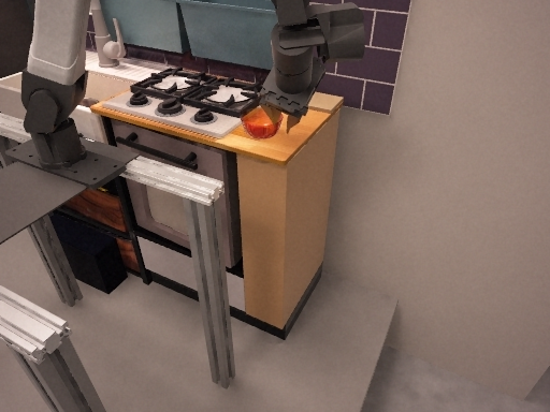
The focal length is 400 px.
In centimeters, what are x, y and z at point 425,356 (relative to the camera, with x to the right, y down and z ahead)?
(44.2, 44.2, 118.0)

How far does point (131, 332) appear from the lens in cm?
101.7

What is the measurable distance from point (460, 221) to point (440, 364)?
0.510 meters

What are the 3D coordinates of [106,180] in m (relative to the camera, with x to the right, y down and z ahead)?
(-0.248, -0.037, 0.594)

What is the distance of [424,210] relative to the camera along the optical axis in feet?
3.020

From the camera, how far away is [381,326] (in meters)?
1.035

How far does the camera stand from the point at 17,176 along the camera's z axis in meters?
0.601

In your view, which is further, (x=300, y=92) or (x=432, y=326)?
(x=432, y=326)

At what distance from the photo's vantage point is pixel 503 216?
0.841m

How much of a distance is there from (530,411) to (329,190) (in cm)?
81.4

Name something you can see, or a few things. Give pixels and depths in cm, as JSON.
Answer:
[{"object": "translucent orange bowl", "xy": [260, 121], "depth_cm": 75.7}, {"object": "faucet lever handle", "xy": [115, 52], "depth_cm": 99.9}, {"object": "stove knob", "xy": [167, 107], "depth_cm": 78.6}]

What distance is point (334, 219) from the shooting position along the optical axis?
3.473 feet

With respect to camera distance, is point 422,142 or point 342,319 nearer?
point 422,142

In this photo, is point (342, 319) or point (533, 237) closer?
point (533, 237)

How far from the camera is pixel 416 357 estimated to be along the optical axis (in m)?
1.202

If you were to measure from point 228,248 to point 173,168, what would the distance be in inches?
11.43

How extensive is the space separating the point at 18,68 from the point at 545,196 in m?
1.237

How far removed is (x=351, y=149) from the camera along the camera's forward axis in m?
0.923
